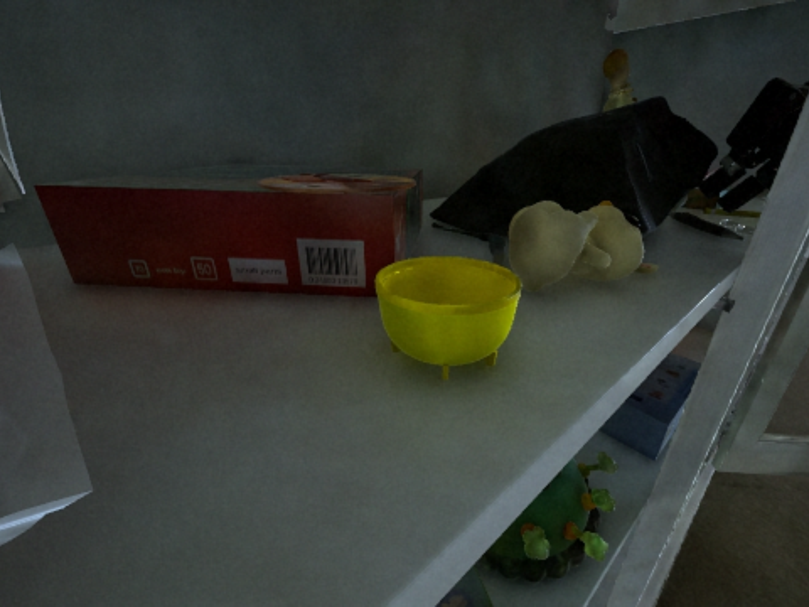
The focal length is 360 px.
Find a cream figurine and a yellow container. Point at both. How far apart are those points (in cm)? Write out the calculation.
Cream figurine: at (570, 241), depth ≈ 19.6 cm
Yellow container: at (467, 302), depth ≈ 17.6 cm
Difference across the image ≈ 6.7 cm
Depth difference = 19.6 - 17.6 = 2.0 cm
Total distance = sqrt(difference across the image^2 + depth difference^2) = sqrt(6.7^2 + 2.0^2) = 7.0 cm
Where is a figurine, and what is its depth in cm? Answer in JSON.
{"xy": [621, 64], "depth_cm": 42.1}
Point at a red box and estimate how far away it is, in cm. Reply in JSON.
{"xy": [354, 230], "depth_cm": 19.5}
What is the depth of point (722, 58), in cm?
67.0
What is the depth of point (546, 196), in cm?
31.8
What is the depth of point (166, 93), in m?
0.322
